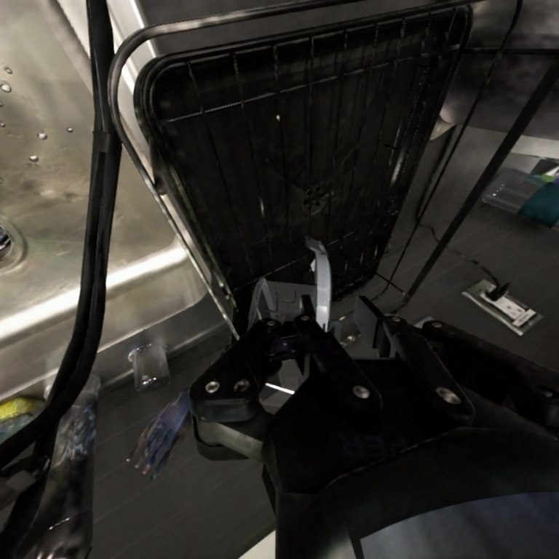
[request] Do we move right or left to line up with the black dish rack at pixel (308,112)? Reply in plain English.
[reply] Relative to the gripper, the black dish rack at pixel (308,112) is on the left.
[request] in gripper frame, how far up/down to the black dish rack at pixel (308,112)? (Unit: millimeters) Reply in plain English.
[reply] The up/down offset of the black dish rack at pixel (308,112) from the tool axis, in gripper coordinates, is 149 mm up.
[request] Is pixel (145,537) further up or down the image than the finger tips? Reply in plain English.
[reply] In the image, pixel (145,537) appears further down.
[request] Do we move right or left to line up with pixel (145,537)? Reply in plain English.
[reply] Relative to the gripper, pixel (145,537) is on the left.
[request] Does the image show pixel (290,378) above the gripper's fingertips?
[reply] No.
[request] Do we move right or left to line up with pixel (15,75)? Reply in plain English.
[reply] Relative to the gripper, pixel (15,75) is on the left.
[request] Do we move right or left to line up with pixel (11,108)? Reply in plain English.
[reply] Relative to the gripper, pixel (11,108) is on the left.
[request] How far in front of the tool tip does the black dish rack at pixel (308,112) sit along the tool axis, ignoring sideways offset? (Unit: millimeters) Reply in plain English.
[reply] To be level with the black dish rack at pixel (308,112), the gripper must still advance 70 mm.
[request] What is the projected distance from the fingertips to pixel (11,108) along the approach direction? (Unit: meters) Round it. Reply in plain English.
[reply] The fingertips would draw even with pixel (11,108) after a forward move of 0.09 m.
